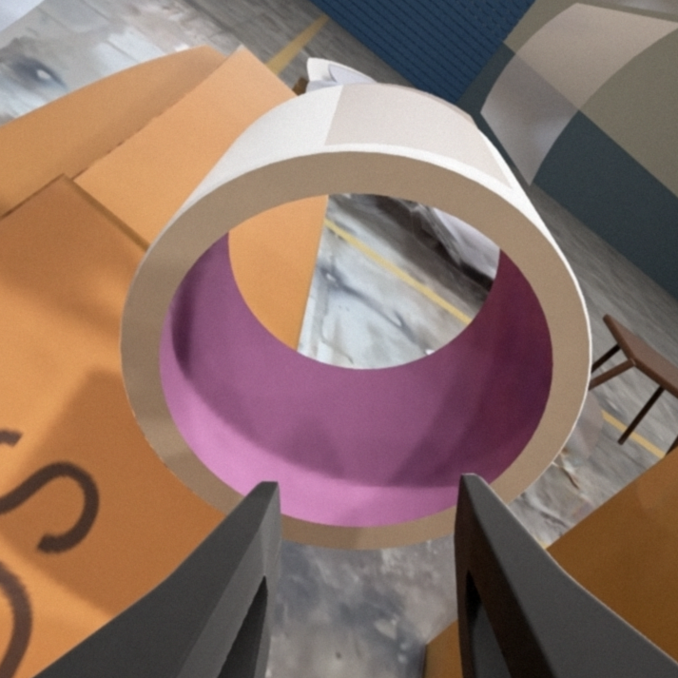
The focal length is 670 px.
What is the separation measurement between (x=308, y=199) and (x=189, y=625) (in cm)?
55.0

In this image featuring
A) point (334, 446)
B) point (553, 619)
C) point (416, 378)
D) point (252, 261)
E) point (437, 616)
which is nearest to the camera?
point (553, 619)

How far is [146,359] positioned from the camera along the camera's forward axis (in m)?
0.146

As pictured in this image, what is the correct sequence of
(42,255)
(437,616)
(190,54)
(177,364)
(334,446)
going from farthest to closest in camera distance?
(437,616) → (190,54) → (42,255) → (334,446) → (177,364)

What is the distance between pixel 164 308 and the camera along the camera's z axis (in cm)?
14.0

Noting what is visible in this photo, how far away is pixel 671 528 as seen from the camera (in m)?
0.960

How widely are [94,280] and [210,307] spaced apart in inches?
5.44

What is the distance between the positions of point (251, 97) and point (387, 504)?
1.937ft

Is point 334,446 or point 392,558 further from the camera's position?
point 392,558

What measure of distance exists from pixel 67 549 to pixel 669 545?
3.102 ft

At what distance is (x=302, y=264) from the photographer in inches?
19.51

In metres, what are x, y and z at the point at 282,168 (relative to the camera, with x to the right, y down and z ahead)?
(-0.010, -0.031, 0.124)

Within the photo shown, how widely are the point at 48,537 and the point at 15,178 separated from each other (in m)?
0.231

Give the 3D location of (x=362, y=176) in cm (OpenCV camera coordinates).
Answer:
(0.5, -3.0, 12.4)

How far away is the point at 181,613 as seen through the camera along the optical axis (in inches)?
2.80

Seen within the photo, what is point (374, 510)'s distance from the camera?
0.172m

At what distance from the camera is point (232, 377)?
191 millimetres

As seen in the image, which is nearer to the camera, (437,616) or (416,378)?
(416,378)

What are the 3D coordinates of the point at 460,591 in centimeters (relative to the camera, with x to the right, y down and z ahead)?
(1.9, 3.9, 10.2)

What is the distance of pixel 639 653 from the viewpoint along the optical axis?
5.9 centimetres

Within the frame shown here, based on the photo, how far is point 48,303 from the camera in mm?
276

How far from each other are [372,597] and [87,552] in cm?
126.4
